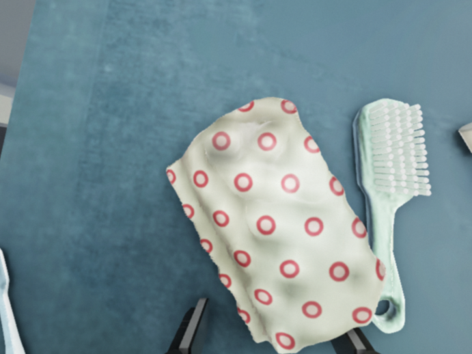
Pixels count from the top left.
State the distance between the gripper fingertips and pixel 0,127. Give it in cm. Number only.
34.8
